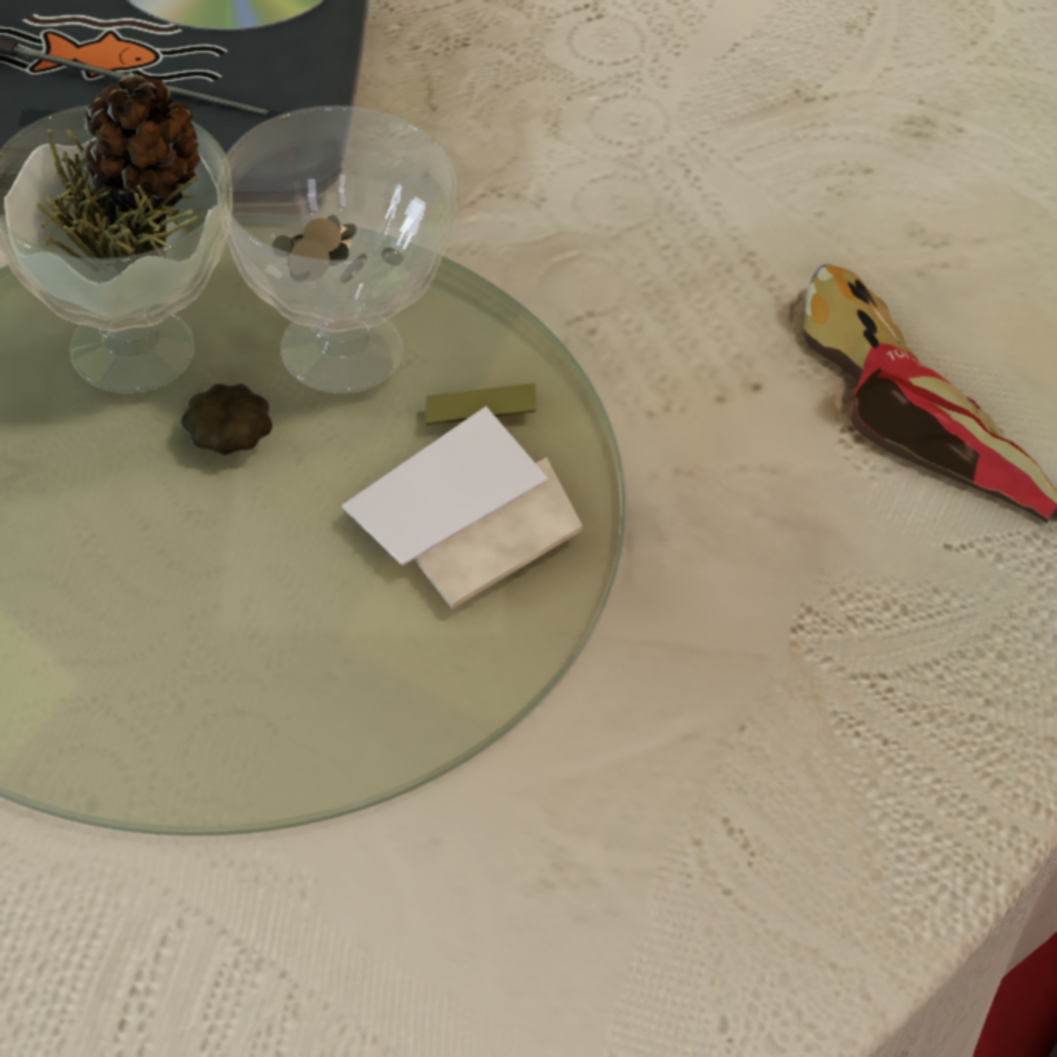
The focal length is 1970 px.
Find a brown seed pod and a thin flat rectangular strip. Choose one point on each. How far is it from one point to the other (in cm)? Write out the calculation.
Brown seed pod: at (218, 425), depth ≈ 82.7 cm
Thin flat rectangular strip: at (512, 402), depth ≈ 86.2 cm
Offset in the image plane ≈ 12.4 cm
Depth offset = 86.2 - 82.7 = 3.5 cm
Total distance = sqrt(offset in the image plane^2 + depth offset^2) = sqrt(12.4^2 + 3.5^2) = 12.9 cm
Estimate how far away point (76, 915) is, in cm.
70.4
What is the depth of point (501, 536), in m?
0.811
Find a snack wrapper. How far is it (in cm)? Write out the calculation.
Pixel: (863, 342)
Edges: (880, 445), (948, 381)
Apparent span = sqrt((948 - 880)^2 + (445 - 381)^2) = 93 px
Actual span ≈ 4.2 cm
Distance from the camera = focal length * actual span / apparent span = 1970 * 4.2 / 93 = 89.0 cm
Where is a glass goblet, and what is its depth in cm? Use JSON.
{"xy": [375, 245], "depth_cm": 85.9}
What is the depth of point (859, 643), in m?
0.802
